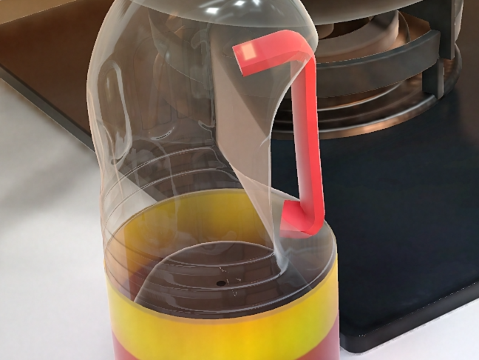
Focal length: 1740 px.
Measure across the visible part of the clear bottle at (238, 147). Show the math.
Physical span ≈ 9.9 cm
Endpoints: (98, 160), (318, 140)
Apparent span = √((318 - 98)² + (160 - 140)²) = 221 px
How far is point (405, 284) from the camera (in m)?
0.916
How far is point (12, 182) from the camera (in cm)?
104.2
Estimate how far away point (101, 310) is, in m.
0.926
